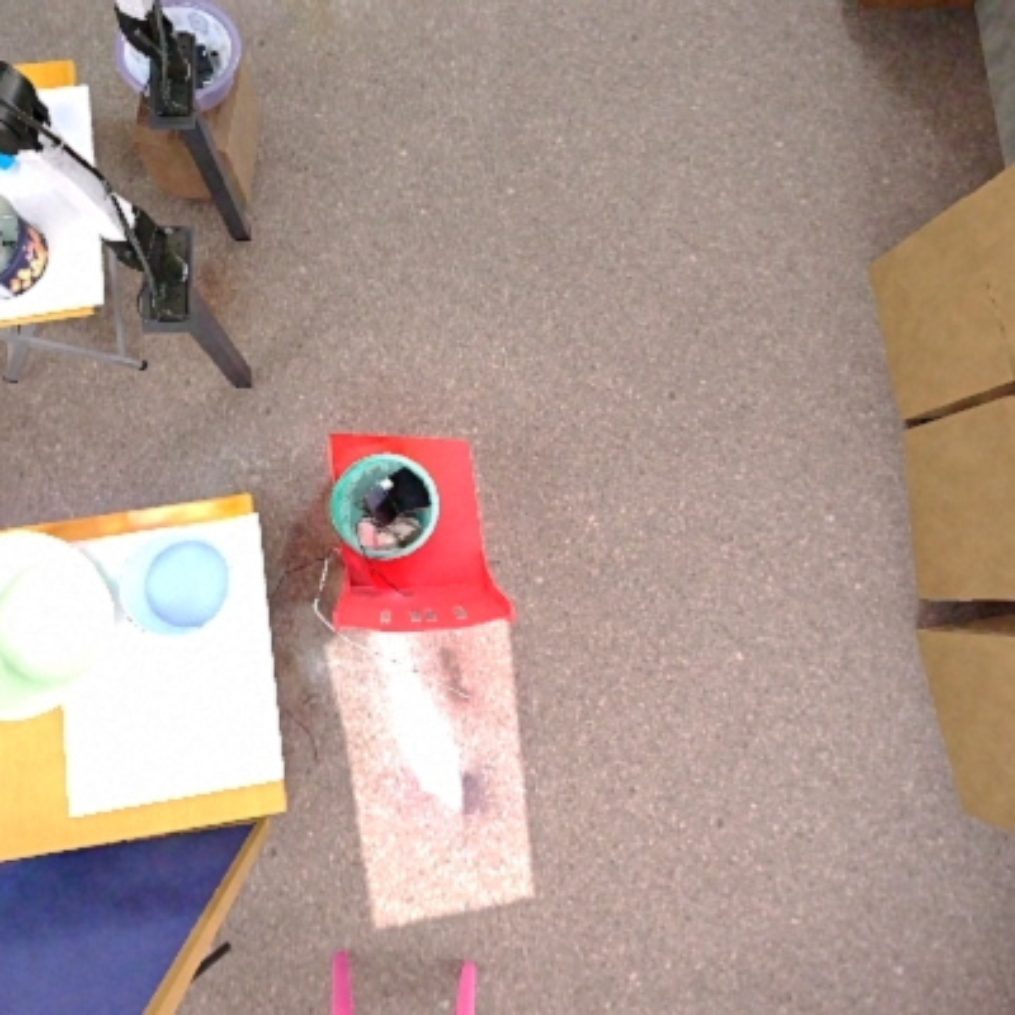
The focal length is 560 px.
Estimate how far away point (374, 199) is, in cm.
173.1
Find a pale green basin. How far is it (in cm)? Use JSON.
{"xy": [41, 592], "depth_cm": 106.5}
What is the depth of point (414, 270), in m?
1.706
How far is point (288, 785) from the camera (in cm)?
150.5
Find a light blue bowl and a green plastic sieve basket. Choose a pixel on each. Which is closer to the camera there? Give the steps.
Light blue bowl: at (186, 582), depth ≈ 107.6 cm
Green plastic sieve basket: at (430, 516), depth ≈ 128.6 cm
Compare the depths: 107.6 < 128.6
Answer: light blue bowl
